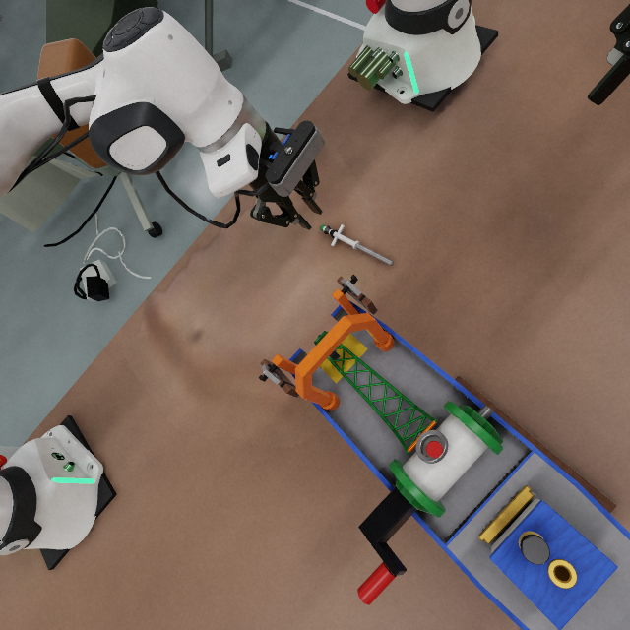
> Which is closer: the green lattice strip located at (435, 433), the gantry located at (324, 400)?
green lattice strip
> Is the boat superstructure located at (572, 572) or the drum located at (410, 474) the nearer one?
boat superstructure
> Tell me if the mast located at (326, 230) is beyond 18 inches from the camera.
Yep
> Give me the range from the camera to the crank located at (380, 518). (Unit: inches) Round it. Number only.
14
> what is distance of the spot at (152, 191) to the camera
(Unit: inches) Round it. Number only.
82
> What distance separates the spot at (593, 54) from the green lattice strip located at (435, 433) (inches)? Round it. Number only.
28
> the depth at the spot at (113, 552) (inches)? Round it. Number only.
27
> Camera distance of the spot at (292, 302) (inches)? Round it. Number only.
29
